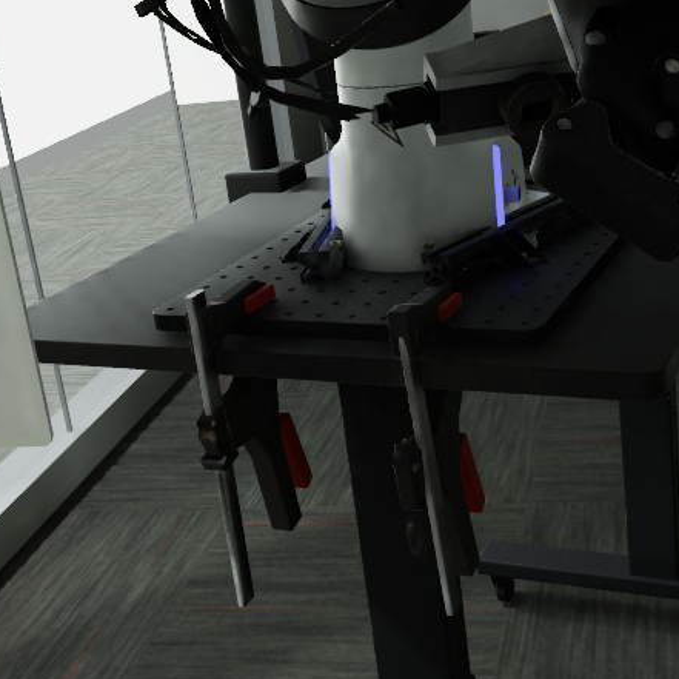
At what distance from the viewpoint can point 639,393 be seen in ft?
2.417

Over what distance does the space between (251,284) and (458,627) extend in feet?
1.262

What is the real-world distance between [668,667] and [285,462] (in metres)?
1.159

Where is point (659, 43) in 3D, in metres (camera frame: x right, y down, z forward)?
(0.112, -0.103, 0.419)

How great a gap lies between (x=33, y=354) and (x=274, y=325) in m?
0.482

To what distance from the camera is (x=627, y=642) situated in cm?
196.2

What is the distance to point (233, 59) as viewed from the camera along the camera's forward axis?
0.465m

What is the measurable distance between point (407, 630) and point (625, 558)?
1020mm

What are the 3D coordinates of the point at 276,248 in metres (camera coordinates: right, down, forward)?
(-0.053, -0.078, 1.053)

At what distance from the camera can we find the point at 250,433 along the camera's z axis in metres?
0.904

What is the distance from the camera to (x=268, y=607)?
2.223 metres

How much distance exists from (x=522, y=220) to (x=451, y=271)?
87 millimetres

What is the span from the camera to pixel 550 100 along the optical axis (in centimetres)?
50.8

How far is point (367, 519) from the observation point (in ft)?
3.460

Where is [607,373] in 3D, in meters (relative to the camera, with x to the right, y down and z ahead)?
(0.164, 0.020, 0.742)

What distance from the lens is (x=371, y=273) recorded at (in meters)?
0.951

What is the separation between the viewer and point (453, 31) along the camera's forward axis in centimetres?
90.2
